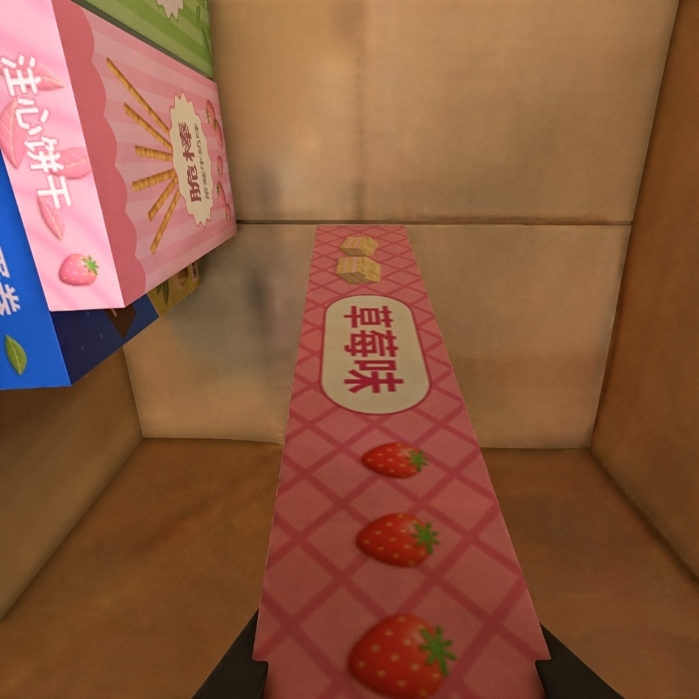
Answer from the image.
Of the pink biscuit box at pixel (76,95) and the pink wafer box at pixel (375,620), the camera is farther from the pink biscuit box.
The range from the camera to the spot at (258,658) is 6.2 cm.
The distance between the lens and the spot at (419,62) is 25.9 cm.
